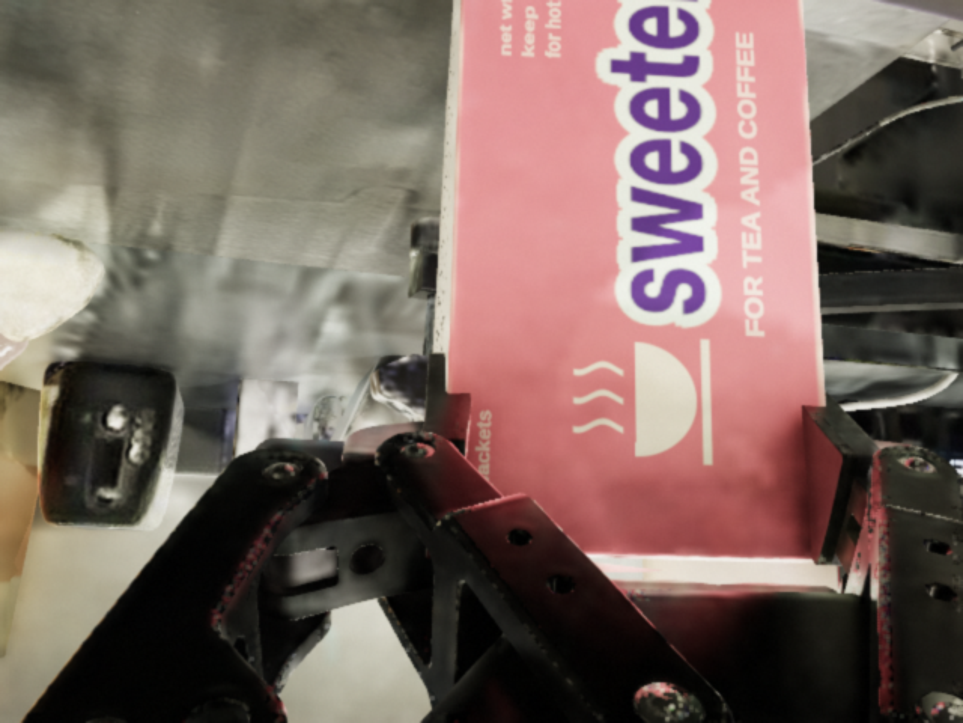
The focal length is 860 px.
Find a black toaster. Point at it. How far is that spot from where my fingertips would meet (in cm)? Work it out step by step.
Where the fingertips would meet: at (607, 396), depth ≈ 17.6 cm
Black toaster: at (133, 407), depth ≈ 97.5 cm
Forward = object depth - fingertip depth = 97.5 - 17.6 = 79.9 cm
Right of the fingertips ≈ -42.1 cm
Down from the fingertips ≈ 4.5 cm
Total distance = √(forward² + right² + down²) = √(79.9² + (-42.1)² + 4.5²) = 90.4 cm
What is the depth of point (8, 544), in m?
1.120
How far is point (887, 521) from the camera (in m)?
0.104
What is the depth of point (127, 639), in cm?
8.5
